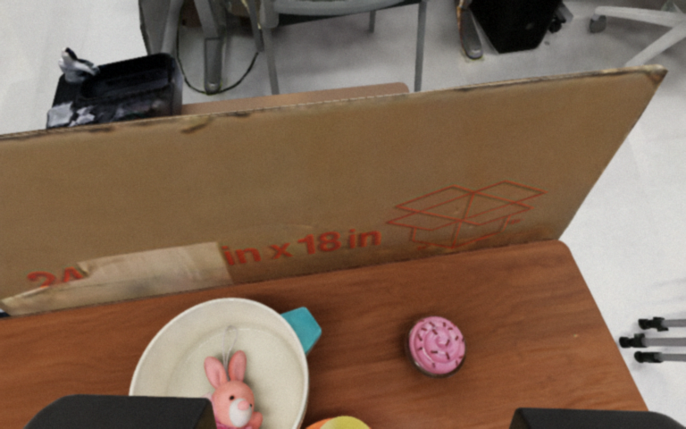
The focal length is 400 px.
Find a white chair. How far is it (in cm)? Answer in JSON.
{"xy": [670, 39], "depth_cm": 150.5}
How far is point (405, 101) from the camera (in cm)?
29.0
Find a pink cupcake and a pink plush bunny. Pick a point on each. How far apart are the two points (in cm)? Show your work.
Pink cupcake: at (438, 355), depth ≈ 30.6 cm
Pink plush bunny: at (225, 406), depth ≈ 29.7 cm
Gap across the image ≈ 16.5 cm
Depth gap = 30.6 - 29.7 = 0.9 cm
Straight-line distance = √(gap across the image² + depth gap²) = √(16.5² + 0.9²) = 16.5 cm
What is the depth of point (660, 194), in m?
1.348
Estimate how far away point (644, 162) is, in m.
1.417
